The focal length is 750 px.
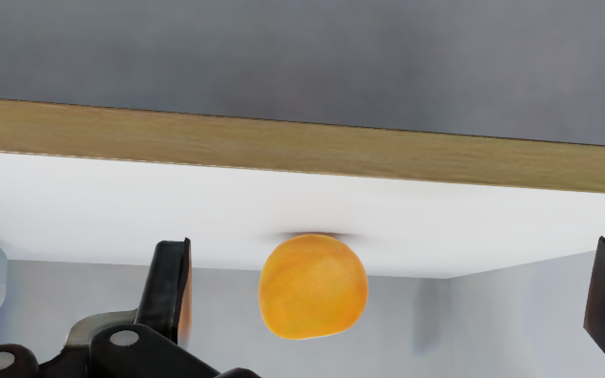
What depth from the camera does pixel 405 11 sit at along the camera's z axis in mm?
657

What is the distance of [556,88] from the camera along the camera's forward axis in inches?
26.82

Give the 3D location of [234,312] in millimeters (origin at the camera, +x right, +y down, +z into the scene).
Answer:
(-51, 91, 547)

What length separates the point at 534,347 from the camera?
481mm

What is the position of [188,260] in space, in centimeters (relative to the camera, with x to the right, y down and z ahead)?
(-2.3, 1.4, 14.7)

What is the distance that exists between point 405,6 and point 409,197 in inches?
15.99

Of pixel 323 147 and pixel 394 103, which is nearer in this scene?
pixel 323 147

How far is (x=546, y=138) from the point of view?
0.67 meters

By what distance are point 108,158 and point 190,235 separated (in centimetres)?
16.1

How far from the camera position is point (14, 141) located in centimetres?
22.5

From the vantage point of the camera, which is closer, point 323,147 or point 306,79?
point 323,147

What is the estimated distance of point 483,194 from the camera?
28.3 centimetres

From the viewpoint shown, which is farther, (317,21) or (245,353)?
(317,21)

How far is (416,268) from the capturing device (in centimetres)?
53.1

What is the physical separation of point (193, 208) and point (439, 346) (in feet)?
1.07

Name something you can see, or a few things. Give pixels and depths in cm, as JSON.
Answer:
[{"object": "orange toy fruit", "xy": [309, 274], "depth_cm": 35.4}]

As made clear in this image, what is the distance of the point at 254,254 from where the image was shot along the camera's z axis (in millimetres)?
465

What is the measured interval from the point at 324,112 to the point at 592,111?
24.5 centimetres
